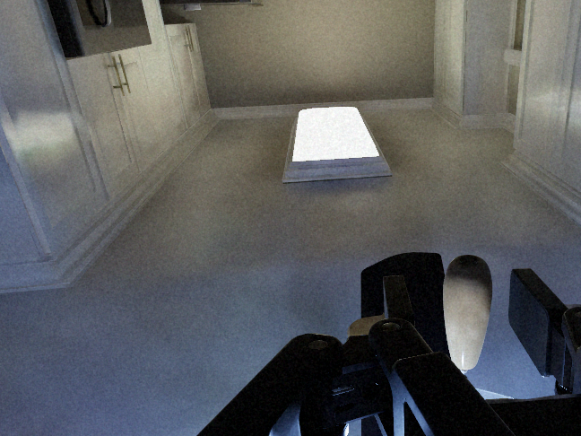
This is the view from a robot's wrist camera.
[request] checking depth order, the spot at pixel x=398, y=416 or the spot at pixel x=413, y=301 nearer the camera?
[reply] The spot at pixel x=398, y=416
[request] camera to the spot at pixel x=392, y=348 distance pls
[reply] Around 10.7cm
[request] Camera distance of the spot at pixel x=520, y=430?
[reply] Around 7.8cm
